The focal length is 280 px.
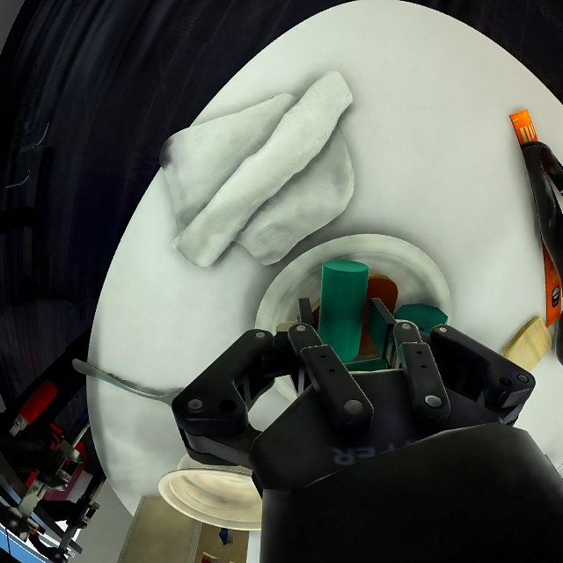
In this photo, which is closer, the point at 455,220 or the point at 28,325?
the point at 455,220

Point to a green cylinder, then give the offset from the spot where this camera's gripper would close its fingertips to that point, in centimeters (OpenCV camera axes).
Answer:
(332, 328), offset (-0.5, 1.0, -0.8)

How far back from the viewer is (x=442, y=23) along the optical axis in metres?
0.12

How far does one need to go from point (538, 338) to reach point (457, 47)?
0.941ft

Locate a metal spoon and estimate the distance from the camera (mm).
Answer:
[84, 366], 232 mm

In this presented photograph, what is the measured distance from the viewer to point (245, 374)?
0.10 meters

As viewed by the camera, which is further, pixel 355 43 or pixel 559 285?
pixel 559 285

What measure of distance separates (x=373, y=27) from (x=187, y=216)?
192 mm

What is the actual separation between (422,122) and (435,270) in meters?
0.10

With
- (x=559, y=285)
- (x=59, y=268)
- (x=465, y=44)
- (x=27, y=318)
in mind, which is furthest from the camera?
(x=27, y=318)

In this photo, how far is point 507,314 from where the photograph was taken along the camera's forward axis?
20.3cm

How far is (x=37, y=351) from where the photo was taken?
118.6cm

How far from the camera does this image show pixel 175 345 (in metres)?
0.22

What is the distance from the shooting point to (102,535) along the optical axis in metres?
0.90

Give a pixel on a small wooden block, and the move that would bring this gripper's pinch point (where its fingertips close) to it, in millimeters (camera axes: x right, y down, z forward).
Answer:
(535, 331), offset (226, 33, 30)

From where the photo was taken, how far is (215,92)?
2.538 feet

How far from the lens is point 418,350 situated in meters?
0.10

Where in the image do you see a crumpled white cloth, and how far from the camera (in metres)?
[219,166], 0.164 metres

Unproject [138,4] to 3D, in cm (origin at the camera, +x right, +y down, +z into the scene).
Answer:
(-57.1, -110.4, 61.4)

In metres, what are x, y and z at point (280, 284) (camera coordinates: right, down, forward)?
(-0.001, 0.002, 0.181)

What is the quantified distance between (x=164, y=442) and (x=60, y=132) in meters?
1.25
